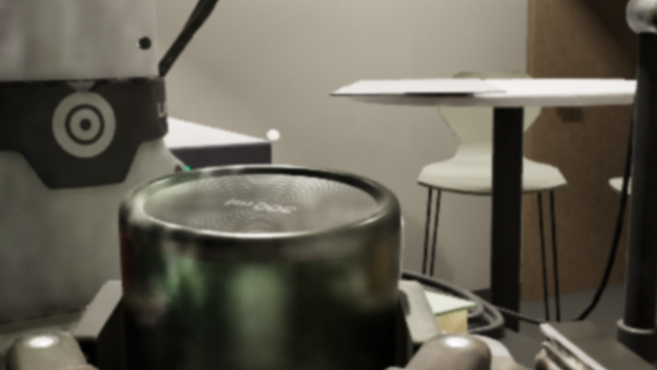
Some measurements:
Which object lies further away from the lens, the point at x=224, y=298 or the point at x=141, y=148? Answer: point at x=141, y=148
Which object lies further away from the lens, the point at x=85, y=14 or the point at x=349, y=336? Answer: point at x=85, y=14
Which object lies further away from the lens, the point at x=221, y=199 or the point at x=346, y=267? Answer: point at x=221, y=199
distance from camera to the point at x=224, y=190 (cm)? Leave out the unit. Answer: 18.3
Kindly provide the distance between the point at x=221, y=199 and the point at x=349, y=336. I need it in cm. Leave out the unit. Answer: 4.4
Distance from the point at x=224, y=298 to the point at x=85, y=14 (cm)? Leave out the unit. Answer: 29.9
